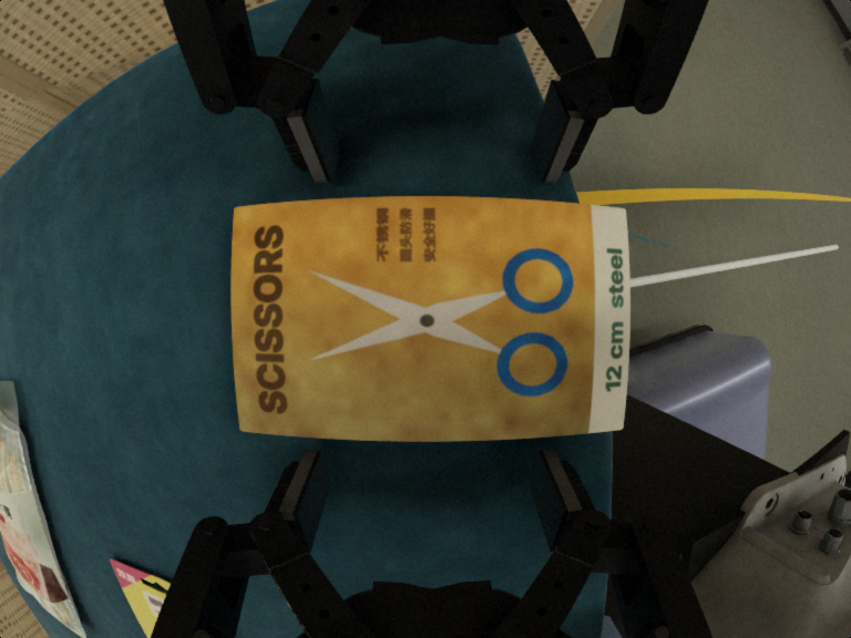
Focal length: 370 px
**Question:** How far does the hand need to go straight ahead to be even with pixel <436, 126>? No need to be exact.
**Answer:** Still 0.04 m.

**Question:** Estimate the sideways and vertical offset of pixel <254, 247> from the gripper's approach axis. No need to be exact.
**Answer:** Move 0.07 m left and 0.09 m up.

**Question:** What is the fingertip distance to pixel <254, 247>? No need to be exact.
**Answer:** Roughly 0.11 m.

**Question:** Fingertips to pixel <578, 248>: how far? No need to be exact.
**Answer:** 0.10 m away.

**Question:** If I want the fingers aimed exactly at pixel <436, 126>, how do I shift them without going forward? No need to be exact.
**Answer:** Slide 0.00 m right and 0.14 m up.

